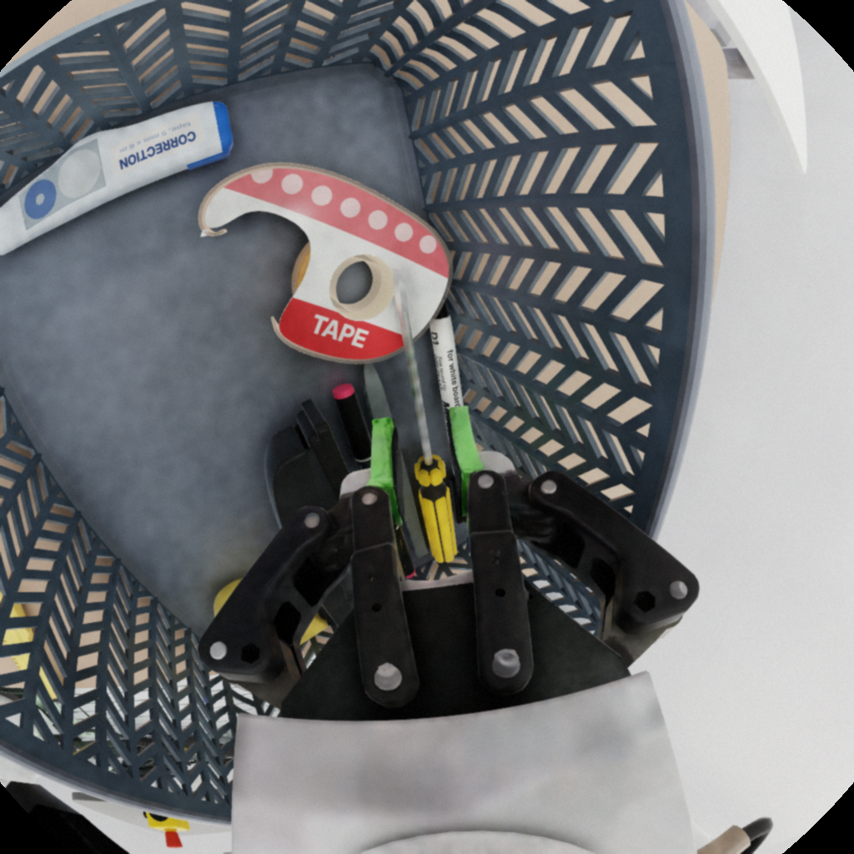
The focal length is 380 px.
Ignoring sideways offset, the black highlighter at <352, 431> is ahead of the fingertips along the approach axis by 1.4 centimeters.
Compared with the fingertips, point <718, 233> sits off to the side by 31.7 centimeters right.
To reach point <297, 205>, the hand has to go left.
